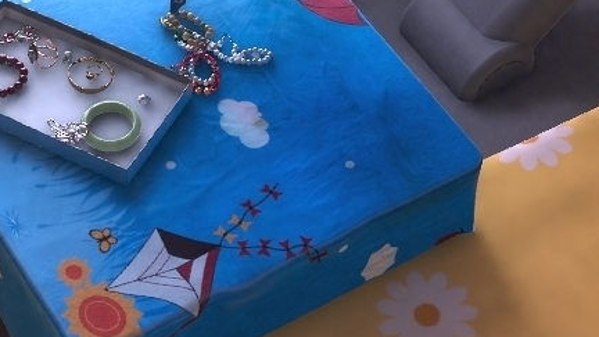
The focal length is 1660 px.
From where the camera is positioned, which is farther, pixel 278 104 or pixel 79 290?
pixel 278 104

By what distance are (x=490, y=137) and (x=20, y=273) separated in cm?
94.3

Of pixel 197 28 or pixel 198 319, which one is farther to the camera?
pixel 197 28

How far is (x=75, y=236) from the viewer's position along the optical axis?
6.864 ft

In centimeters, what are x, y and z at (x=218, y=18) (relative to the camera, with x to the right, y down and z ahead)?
(-11.4, -21.1, 233.5)

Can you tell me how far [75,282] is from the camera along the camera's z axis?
205.0 centimetres

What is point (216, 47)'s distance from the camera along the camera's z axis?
2299 millimetres

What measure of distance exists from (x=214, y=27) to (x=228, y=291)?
1.451 ft

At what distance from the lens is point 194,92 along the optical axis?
88.56 inches

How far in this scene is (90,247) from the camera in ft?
6.83

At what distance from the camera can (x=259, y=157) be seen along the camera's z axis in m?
2.19

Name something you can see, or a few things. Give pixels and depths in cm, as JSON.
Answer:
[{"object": "multicolour bead bracelet", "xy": [197, 21], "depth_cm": 231.6}, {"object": "dark red bead bracelet", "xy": [22, 81], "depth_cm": 222.4}, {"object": "white pearl necklace", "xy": [269, 54], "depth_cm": 229.1}, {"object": "green jade bangle", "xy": [92, 142], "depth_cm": 216.4}]

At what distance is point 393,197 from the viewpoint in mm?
2166

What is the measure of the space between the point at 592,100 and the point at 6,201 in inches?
43.26

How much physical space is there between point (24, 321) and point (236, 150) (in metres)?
0.35

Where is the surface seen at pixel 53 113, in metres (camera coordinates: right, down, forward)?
(-0.328, -0.074, 2.207)

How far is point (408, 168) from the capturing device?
86.49 inches

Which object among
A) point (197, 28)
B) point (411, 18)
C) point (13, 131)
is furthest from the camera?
point (411, 18)
